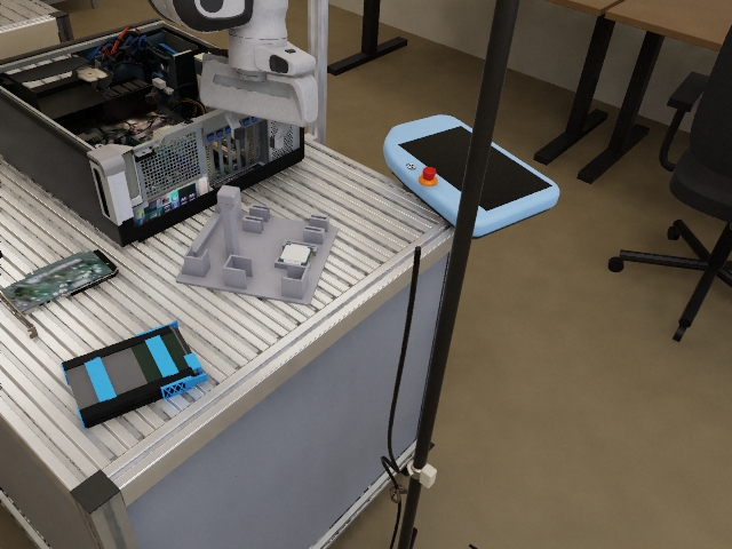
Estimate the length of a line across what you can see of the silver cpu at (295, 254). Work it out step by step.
Physical size ≈ 4.7 cm
Opposite edges: (282, 252), (310, 257)
Size in pixels = √((310 − 282)² + (257 − 252)²) = 28 px
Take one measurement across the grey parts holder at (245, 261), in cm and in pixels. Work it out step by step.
Physical size ≈ 22.7 cm
Opposite edges: (199, 232), (322, 272)
Size in pixels = √((322 − 199)² + (272 − 232)²) = 129 px
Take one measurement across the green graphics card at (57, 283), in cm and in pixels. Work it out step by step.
Physical size ≈ 16.9 cm
Opposite edges: (16, 314), (101, 251)
Size in pixels = √((101 − 16)² + (314 − 251)²) = 106 px
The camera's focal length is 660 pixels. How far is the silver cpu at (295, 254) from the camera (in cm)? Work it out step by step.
Distance = focal length × physical size ÷ size in pixels = 660 × 4.7 ÷ 28 = 110.8 cm
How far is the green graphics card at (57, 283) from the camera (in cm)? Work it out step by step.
Distance = focal length × physical size ÷ size in pixels = 660 × 16.9 ÷ 106 = 105.2 cm
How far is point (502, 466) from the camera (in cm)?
178.6
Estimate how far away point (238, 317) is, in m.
1.01
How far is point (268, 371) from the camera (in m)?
0.93
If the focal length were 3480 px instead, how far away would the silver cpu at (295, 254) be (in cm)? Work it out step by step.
Distance = focal length × physical size ÷ size in pixels = 3480 × 4.7 ÷ 28 = 584.1 cm
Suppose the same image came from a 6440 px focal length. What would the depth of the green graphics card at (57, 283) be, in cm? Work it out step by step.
Distance = focal length × physical size ÷ size in pixels = 6440 × 16.9 ÷ 106 = 1026.8 cm
